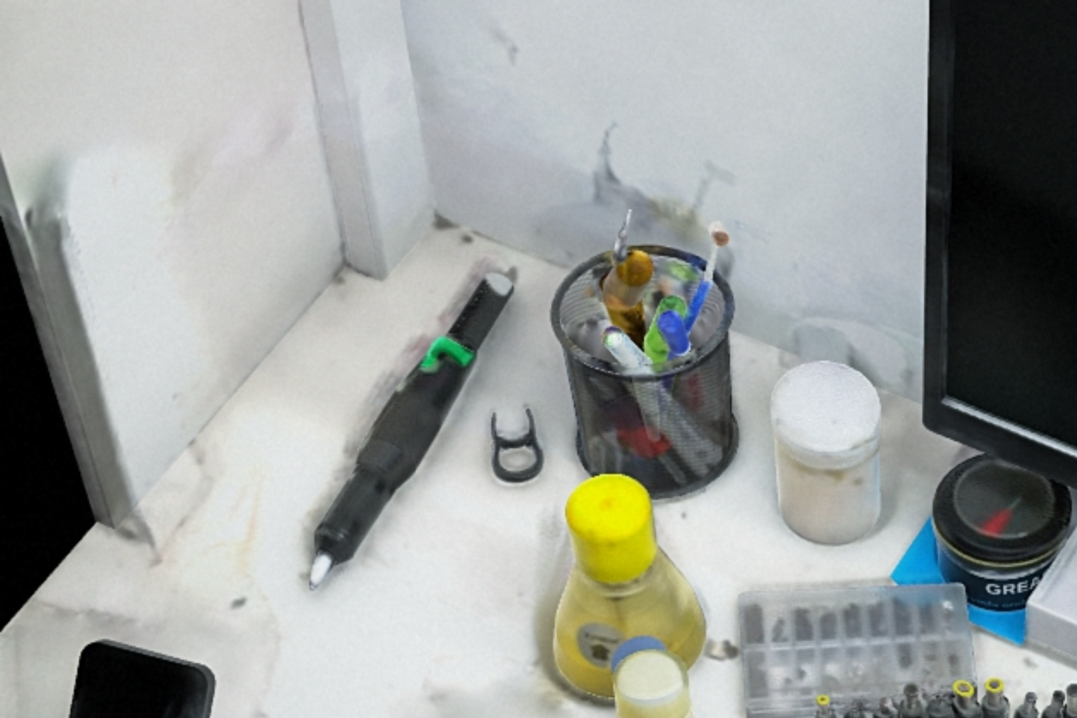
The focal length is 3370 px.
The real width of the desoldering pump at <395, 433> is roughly 0.03 m.
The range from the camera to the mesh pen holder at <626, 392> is 1.66 m.
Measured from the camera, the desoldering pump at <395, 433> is 1.72 m away.
